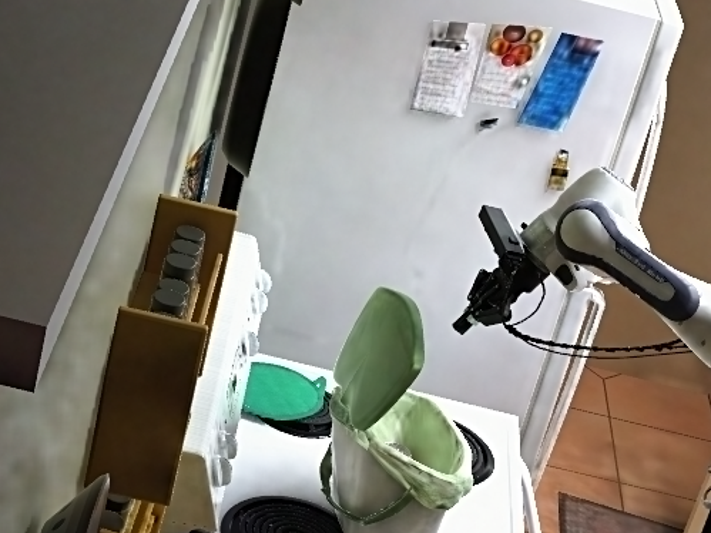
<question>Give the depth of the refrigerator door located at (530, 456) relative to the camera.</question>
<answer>Approximately 3.88 meters</answer>
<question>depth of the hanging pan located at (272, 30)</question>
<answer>Approximately 2.40 meters</answer>
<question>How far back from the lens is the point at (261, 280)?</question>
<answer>Approximately 3.39 meters</answer>
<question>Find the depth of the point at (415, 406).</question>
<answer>Approximately 3.15 meters</answer>
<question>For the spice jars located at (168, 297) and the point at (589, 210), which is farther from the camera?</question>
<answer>The point at (589, 210)</answer>
